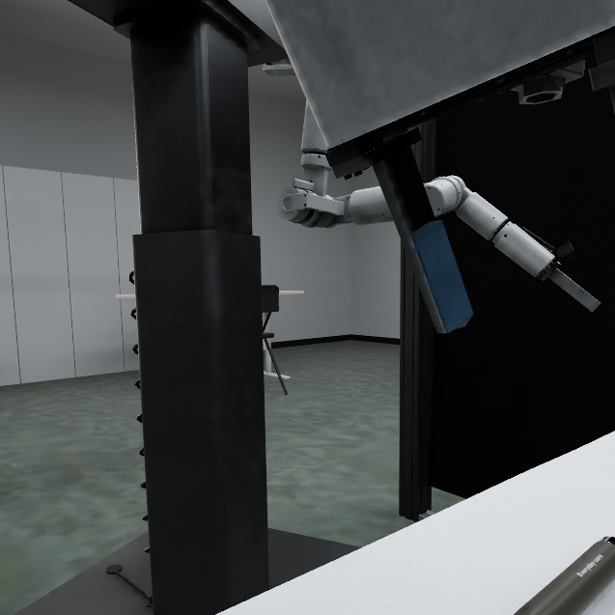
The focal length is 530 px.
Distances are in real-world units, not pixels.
The vector from the spot at column 365, row 83 to the spot at column 455, row 491 has a length of 1669 millimeters.
Of the two, the spot at column 416, row 496 and the spot at column 365, row 83, the farther is the spot at column 416, row 496.
Seen from the camera, of the spot at column 320, row 69 and the spot at column 404, row 515 the further one is the spot at column 404, row 515.
In the real scene, the spot at column 320, row 69 and the spot at column 404, row 515 are separated by 1773 millimeters, point to point.
The 3D distance between the spot at column 416, row 496 and the spot at column 597, row 496 comes to 1412 millimeters.
